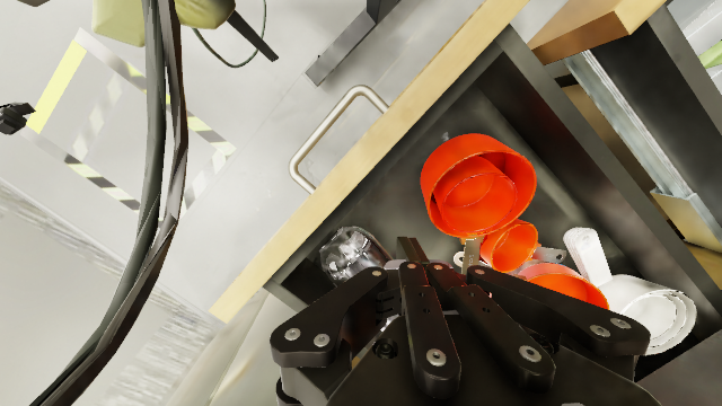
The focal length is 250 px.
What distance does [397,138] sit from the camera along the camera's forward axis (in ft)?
0.553

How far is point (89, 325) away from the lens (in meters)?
1.171

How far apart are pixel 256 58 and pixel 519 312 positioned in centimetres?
103.7

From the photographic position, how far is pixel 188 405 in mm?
586

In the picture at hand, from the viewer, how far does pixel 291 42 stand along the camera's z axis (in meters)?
0.857

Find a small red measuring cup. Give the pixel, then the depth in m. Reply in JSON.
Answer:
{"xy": [504, 247], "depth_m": 0.276}

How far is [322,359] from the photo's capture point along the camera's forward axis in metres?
0.074

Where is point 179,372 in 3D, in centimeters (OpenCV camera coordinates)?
(-91.0, 85.3, 125.2)

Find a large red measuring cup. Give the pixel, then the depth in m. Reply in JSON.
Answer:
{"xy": [477, 147], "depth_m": 0.195}

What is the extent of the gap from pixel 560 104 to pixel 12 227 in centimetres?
181.3

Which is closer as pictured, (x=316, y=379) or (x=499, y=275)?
(x=316, y=379)

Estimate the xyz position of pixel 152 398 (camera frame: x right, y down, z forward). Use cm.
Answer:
(-108.4, 101.9, 129.9)

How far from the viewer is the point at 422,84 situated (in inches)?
6.28

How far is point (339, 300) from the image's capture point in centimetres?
9.7

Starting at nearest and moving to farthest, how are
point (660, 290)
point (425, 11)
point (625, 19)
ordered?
1. point (625, 19)
2. point (660, 290)
3. point (425, 11)

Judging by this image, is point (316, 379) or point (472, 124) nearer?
point (316, 379)

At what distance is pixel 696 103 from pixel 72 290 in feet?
6.112

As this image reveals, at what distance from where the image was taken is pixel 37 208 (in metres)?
1.013

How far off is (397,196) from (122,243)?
1.326 m
